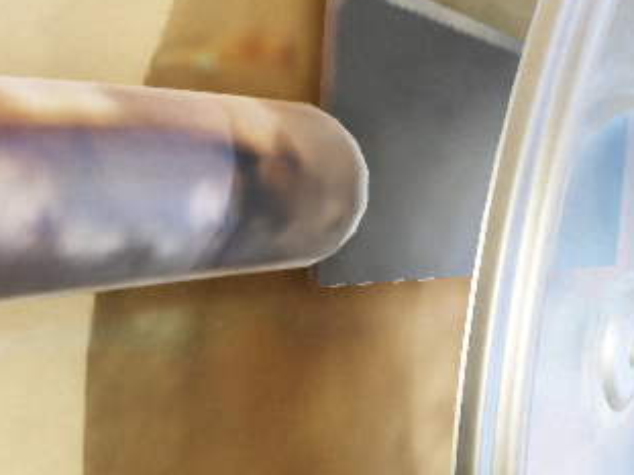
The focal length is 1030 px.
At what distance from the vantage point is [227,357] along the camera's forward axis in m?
0.22

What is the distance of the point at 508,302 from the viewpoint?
0.559ft

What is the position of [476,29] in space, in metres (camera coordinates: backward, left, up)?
(-0.282, -0.043, 0.056)

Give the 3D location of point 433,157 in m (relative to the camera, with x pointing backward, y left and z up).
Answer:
(-0.269, -0.030, 0.021)

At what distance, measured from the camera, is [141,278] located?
18.0cm

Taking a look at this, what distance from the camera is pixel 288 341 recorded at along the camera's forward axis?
0.23 metres

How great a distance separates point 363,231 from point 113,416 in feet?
0.26

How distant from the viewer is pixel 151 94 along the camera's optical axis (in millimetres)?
181

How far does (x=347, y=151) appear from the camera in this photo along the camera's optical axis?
214 mm

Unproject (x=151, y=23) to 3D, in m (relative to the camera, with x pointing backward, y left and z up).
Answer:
(-0.198, 0.029, 0.038)

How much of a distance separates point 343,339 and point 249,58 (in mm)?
72

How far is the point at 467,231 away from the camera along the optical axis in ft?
0.94

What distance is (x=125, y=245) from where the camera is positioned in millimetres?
170

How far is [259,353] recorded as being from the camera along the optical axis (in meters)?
0.23

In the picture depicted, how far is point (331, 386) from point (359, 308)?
21 millimetres
